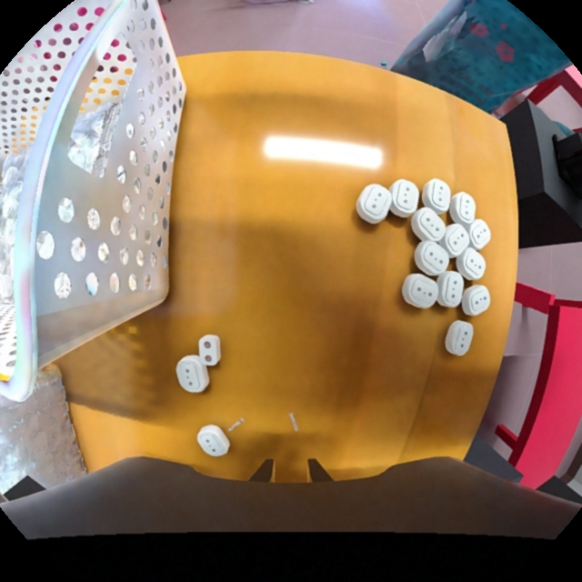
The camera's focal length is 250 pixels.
farther from camera: point x=456, y=159 or the white perforated basket at x=35, y=334? Point x=456, y=159.
Say whether the white plastic housing at x=188, y=374 is located less than 0.08 m from the camera that shot this. Return a boolean. False
Tell me the distance from the viewpoint to the white plastic component at x=408, y=204. Approx. 0.130 m.
distance camera point x=73, y=147 Approx. 0.124 m.
For this image, determine the depth of point x=371, y=227. Approx. 0.143 m.
0.27 m: is point x=107, y=254 farther than that from the camera? Return a boolean. False
Not the pixel distance, the real one: how far is the white plastic component at x=408, y=204 from the white plastic housing at x=188, y=374? Approx. 0.164 m.
Depth estimate for point x=194, y=386, please. Approx. 0.135 m.
